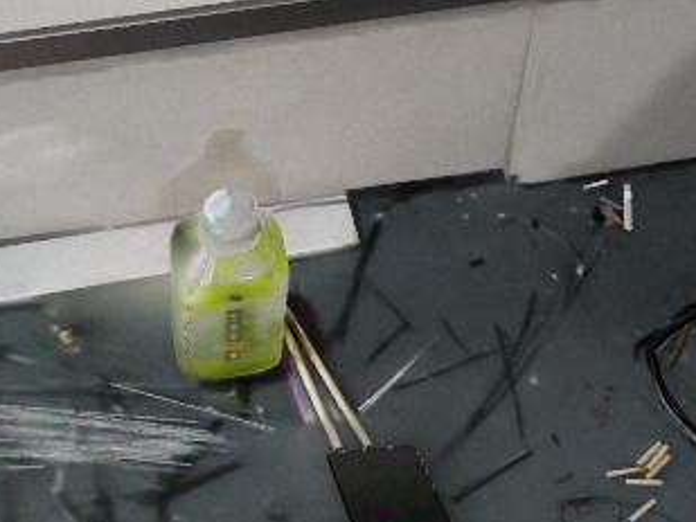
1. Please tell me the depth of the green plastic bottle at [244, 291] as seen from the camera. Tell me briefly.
Maybe 110 cm.
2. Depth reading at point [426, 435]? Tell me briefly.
Estimated at 119 cm.
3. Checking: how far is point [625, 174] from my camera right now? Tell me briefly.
Roughly 135 cm from the viewpoint.
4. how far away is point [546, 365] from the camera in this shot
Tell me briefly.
Maybe 123 cm.
